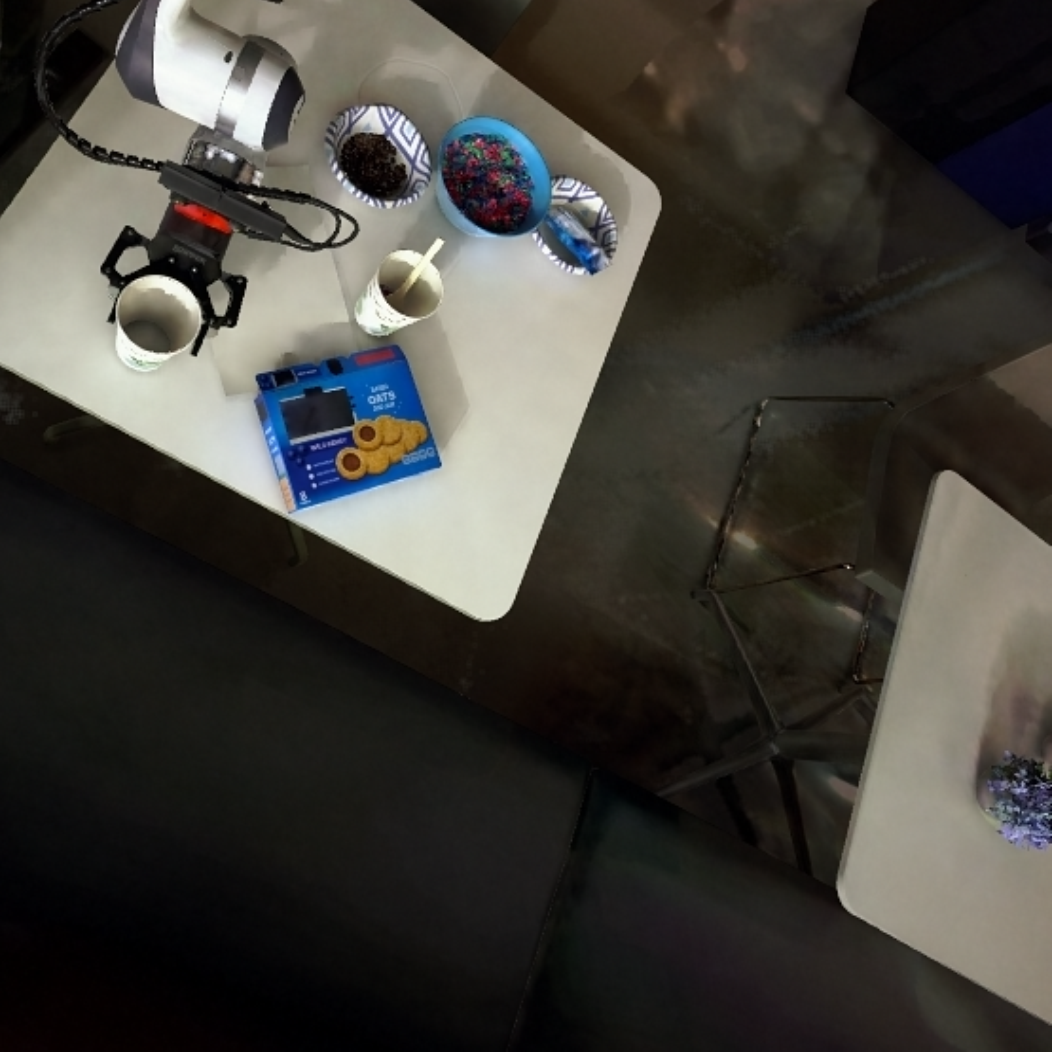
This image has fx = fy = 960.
- checking depth order, the paper coffee cup located at column 165, row 332 or the purple potted plant located at column 1018, row 791 nearer the camera?
- the paper coffee cup
- From this photo, how wide is the patterned paper bowl located at column 385, row 120 in m?
- around 0.15 meters
- Verify: width of the blue snack box > 0.5 meters? Answer yes or no.
- no
- Which one is more distant from the lens: the blue snack box or the dark furniture located at column 1001, row 408?
- the dark furniture
